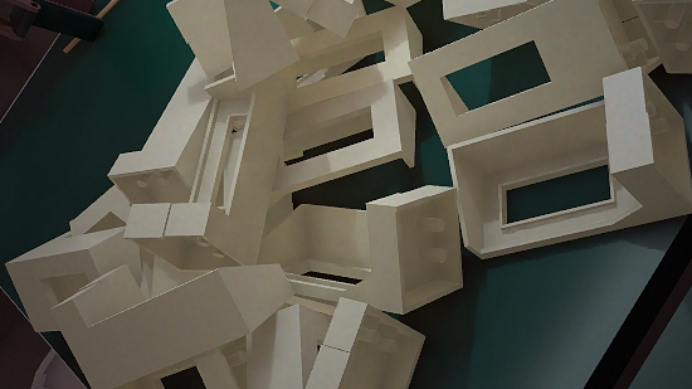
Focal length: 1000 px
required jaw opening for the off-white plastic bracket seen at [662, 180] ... 57 mm
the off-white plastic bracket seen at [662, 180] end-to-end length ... 108 mm
